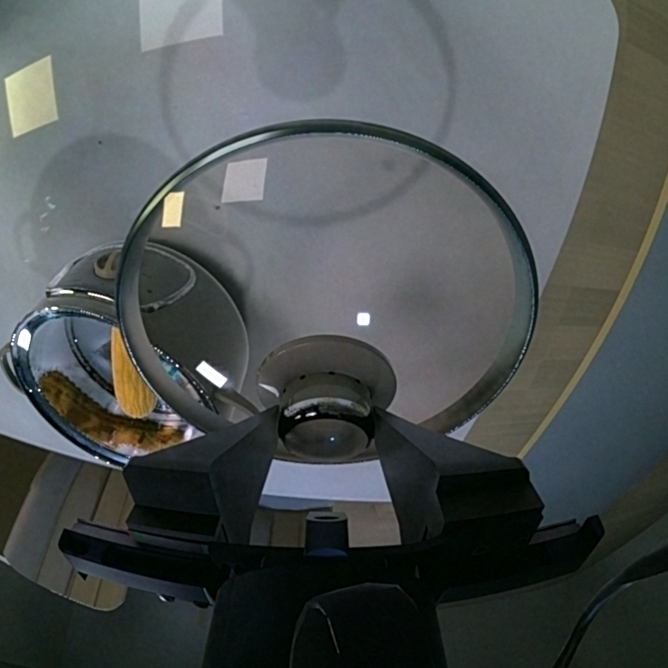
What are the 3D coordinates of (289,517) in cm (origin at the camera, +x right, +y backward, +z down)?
(-17.5, -127.4, 72.4)

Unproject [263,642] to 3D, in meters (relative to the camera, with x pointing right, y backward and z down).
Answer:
(-0.012, -0.046, 0.055)

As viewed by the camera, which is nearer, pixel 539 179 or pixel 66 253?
pixel 539 179

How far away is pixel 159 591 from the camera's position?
7.7cm

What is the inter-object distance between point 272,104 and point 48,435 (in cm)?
77.7

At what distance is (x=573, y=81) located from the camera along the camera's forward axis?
8.81 inches

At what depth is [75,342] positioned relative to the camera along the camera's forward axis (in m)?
0.356

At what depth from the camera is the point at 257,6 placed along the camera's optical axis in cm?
20.1

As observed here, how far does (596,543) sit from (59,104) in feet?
1.596

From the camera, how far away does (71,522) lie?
85.9 centimetres

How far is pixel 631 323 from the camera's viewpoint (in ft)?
4.244

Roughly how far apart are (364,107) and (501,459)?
28.5cm

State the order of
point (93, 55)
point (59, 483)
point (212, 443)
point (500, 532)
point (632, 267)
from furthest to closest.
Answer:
1. point (632, 267)
2. point (59, 483)
3. point (93, 55)
4. point (212, 443)
5. point (500, 532)

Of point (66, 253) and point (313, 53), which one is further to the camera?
point (66, 253)

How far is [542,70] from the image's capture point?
0.732ft

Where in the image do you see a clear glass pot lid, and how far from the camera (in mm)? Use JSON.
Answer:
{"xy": [209, 315], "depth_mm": 151}

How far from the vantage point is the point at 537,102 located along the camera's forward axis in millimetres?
243

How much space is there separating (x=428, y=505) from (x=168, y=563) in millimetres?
80
